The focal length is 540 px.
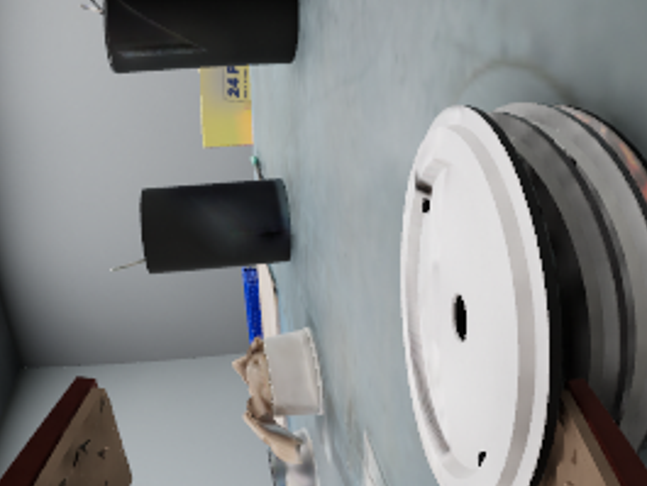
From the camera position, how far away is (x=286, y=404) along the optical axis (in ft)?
1.55

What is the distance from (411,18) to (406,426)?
0.628 ft

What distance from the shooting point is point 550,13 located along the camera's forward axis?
0.11m

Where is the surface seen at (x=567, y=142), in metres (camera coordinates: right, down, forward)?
(0.047, -0.018, 0.095)

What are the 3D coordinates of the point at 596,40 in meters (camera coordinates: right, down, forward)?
(0.059, -0.043, 0.100)

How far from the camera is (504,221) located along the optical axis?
8.1 centimetres

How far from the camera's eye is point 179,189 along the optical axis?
1.851 feet

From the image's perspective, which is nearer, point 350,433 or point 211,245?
point 350,433

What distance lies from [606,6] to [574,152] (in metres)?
0.04

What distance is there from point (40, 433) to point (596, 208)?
96 mm

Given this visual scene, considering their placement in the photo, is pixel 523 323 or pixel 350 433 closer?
pixel 523 323

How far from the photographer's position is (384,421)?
0.30 metres

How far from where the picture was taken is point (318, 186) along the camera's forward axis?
407 millimetres

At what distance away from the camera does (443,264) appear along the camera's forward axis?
0.419 feet

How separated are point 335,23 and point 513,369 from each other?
279 mm

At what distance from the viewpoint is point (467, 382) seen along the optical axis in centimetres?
11.2

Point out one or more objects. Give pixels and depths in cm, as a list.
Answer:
- round white cap (472, 411): 10.8 cm
- off-white short cylinder (306, 382): 47.2 cm
